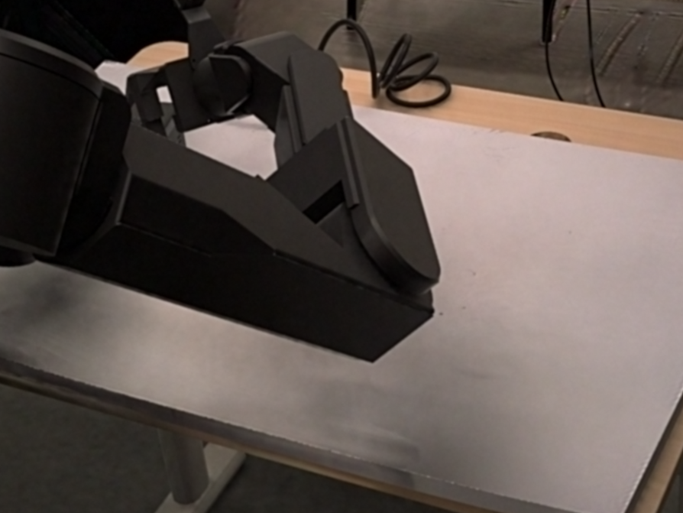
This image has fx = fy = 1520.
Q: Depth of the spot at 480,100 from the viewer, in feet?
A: 5.6ft
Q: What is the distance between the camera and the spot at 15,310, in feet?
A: 4.7ft
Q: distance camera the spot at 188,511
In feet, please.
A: 6.8ft
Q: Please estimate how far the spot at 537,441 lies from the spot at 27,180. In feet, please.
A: 1.9ft
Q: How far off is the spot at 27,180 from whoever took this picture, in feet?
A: 2.6ft
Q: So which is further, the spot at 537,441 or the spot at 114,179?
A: the spot at 537,441
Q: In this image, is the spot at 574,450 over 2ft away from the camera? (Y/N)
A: Y
